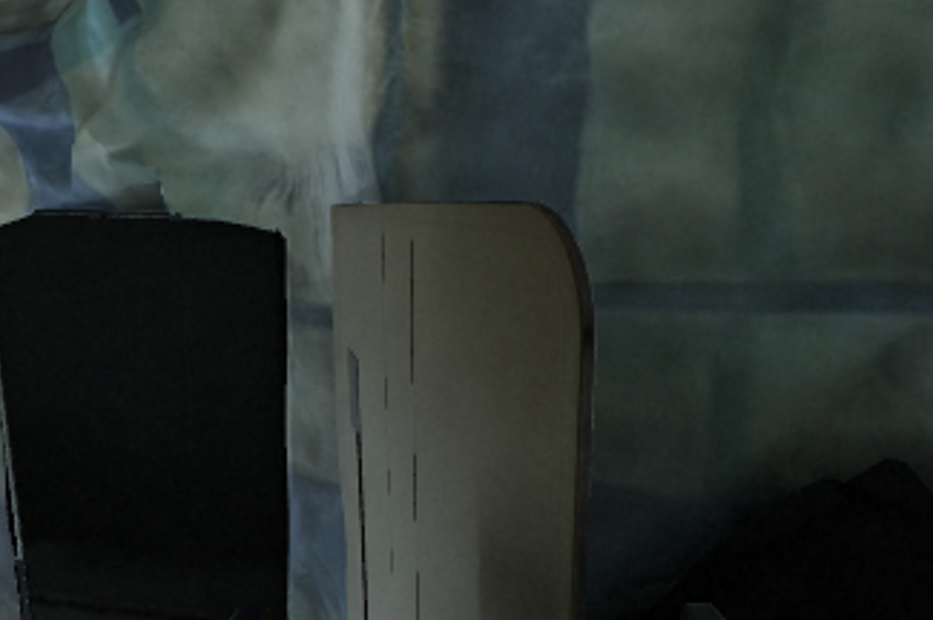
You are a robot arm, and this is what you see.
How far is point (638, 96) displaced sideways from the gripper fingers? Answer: Right: 5.9 cm.
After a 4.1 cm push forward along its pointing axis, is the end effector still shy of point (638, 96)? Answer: Yes.
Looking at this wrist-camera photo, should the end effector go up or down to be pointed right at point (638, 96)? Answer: Up.
